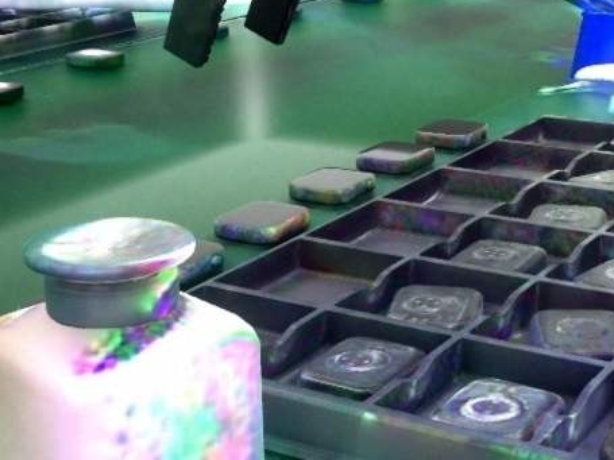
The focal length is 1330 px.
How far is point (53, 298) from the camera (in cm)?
36.1
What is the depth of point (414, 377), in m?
0.50
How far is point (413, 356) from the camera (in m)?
0.52
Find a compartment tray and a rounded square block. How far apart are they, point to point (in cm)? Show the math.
Compartment tray: pixel (81, 26), depth: about 135.4 cm
Rounded square block: pixel (381, 162), depth: about 82.5 cm
Gap in the image plane: about 33.0 cm
Depth gap = 135.4 - 82.5 = 52.9 cm
Total distance = sqrt(gap in the image plane^2 + depth gap^2) = sqrt(33.0^2 + 52.9^2) = 62.3 cm
